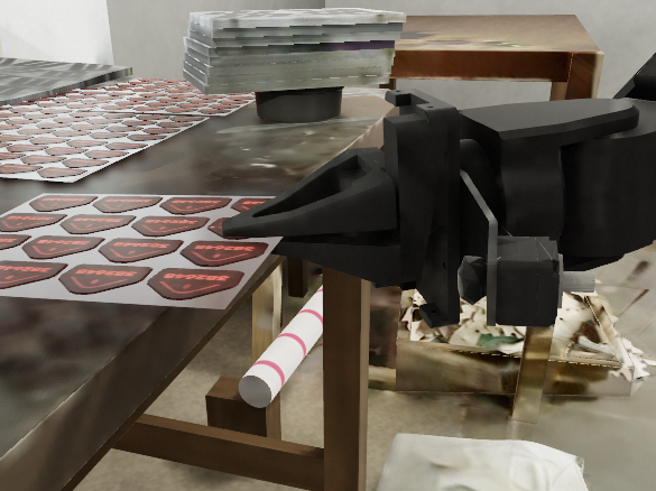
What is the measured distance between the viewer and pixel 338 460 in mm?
1009

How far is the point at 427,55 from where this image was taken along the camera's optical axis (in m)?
1.306

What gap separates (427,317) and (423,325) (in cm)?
147.8

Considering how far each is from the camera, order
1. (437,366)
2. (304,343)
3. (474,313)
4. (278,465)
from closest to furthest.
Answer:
(278,465) < (304,343) < (437,366) < (474,313)

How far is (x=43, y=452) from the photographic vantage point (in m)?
0.229

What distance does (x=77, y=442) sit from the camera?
0.814 ft

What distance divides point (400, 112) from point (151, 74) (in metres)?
1.608

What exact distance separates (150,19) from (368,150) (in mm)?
1622

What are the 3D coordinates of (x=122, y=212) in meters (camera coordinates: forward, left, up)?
(0.343, 0.105, 0.017)

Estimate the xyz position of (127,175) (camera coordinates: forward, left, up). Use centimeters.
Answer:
(51.2, 15.4, 5.4)

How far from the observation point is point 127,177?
0.507 m

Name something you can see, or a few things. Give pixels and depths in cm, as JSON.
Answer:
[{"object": "red sticker sheet", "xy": [29, 248], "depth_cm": 30.3}]

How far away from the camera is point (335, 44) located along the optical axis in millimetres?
653

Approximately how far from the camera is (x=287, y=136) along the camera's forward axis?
635mm

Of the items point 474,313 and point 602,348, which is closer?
point 602,348

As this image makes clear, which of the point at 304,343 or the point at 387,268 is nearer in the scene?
the point at 387,268

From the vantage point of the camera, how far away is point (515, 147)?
0.289 metres

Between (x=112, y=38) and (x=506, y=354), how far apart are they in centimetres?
121.5
